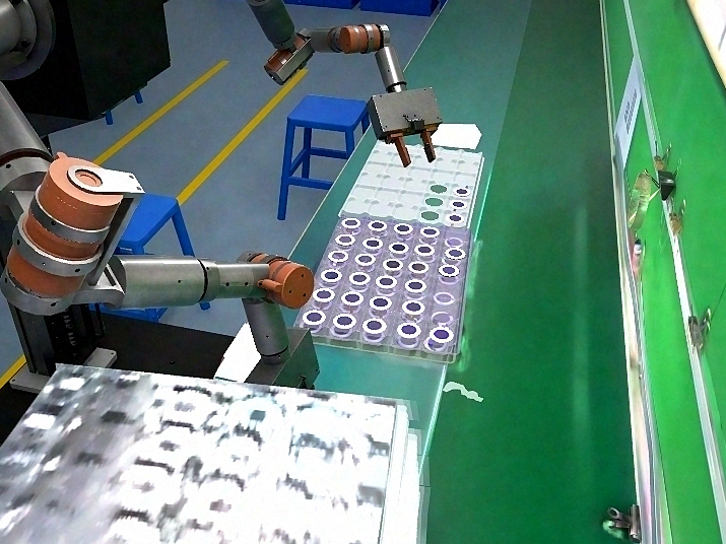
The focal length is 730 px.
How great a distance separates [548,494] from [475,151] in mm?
1175

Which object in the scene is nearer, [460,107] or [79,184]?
[79,184]

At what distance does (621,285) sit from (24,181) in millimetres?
1170

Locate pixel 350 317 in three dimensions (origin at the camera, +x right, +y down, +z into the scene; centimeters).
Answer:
(-2.3, 8.4, 134.3)

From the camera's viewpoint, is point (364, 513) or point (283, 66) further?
point (283, 66)

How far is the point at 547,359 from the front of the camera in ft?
4.291

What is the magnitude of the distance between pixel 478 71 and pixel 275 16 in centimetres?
111.2

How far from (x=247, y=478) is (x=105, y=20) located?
831 mm

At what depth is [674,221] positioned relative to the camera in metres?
1.088

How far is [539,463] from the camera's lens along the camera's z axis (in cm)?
110.9

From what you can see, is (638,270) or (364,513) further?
(638,270)

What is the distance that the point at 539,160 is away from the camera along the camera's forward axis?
199.2cm

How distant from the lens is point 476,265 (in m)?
1.557

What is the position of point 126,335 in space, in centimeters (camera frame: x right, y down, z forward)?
(-61.2, 16.4, 187.5)

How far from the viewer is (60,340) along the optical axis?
1.682 meters

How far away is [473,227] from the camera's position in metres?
1.686

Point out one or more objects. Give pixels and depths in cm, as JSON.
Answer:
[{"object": "small dark clip", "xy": [624, 522], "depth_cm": 101.6}, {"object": "clear plastic pocket tray", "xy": [437, 313], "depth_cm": 136.4}]

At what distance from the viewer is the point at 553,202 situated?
179.7 centimetres
